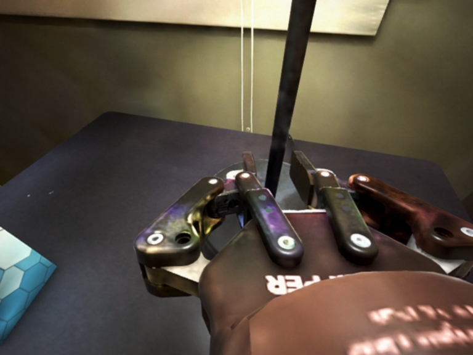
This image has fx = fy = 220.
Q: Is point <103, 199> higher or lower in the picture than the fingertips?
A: lower
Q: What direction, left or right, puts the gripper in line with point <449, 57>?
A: right
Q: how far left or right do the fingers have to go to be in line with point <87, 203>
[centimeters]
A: 17.7 to the left
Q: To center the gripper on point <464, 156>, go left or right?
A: right
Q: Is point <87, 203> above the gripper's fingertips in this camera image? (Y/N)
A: N
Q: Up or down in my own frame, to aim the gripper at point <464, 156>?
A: down
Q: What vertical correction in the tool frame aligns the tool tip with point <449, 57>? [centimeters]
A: 7.4 up
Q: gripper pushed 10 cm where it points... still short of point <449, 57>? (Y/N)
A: Y
